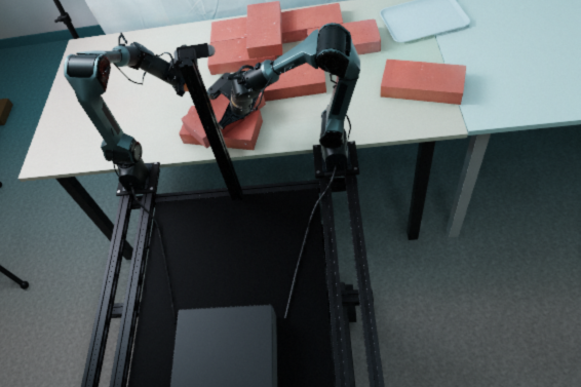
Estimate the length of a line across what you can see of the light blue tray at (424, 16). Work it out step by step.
Physical size ≈ 26.3 cm
Edges: (387, 27), (461, 7)
Apparent size = √((461 - 387)² + (27 - 7)²) = 77 px
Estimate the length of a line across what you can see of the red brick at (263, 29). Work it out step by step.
Physical size ≈ 12.5 cm
Edges: (246, 30), (282, 29)
Apparent size = √((282 - 246)² + (30 - 29)²) = 36 px
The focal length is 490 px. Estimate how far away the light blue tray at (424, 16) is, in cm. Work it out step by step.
Distance = focal length · physical size / apparent size = 490 · 26.3 / 77 = 167.4 cm
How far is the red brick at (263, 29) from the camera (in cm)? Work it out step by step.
Distance = focal length · physical size / apparent size = 490 · 12.5 / 36 = 170.1 cm
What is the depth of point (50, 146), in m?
1.693
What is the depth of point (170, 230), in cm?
141.8
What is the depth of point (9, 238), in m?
2.436
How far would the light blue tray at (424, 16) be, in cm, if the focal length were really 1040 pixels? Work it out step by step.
Distance = focal length · physical size / apparent size = 1040 · 26.3 / 77 = 355.2 cm
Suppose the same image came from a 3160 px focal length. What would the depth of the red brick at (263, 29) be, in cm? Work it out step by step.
Distance = focal length · physical size / apparent size = 3160 · 12.5 / 36 = 1097.2 cm
